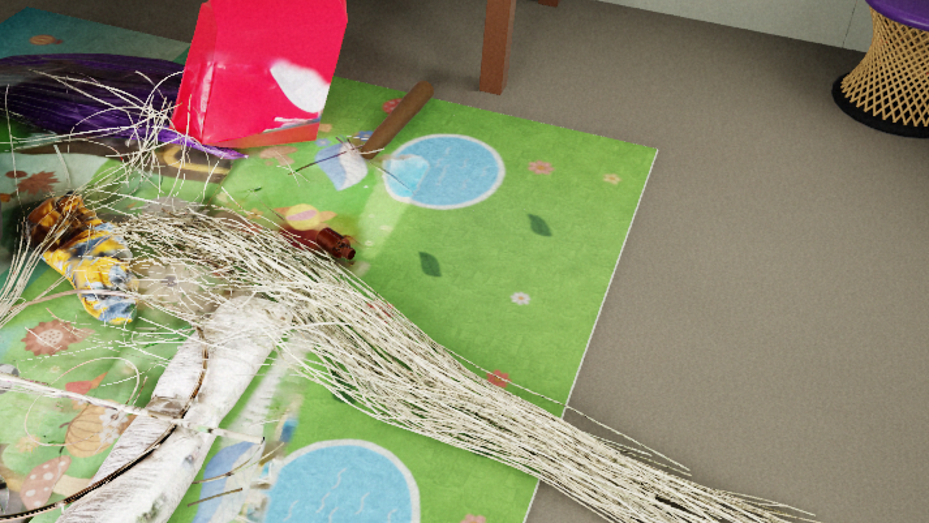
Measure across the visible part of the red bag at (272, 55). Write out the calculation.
Actual span ≈ 32.1 cm
Opposite edges: (194, 35), (333, 72)
Span in pixels = √((333 - 194)² + (72 - 35)²) = 144 px
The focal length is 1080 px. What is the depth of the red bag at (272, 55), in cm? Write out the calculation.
Depth = focal length · actual span / span in pixels = 1080 · 32.1 / 144 = 240.8 cm
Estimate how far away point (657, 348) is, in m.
2.037
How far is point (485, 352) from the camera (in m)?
1.993
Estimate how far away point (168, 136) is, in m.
2.484
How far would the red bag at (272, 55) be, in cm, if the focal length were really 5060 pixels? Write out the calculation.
Depth = focal length · actual span / span in pixels = 5060 · 32.1 / 144 = 1128.0 cm
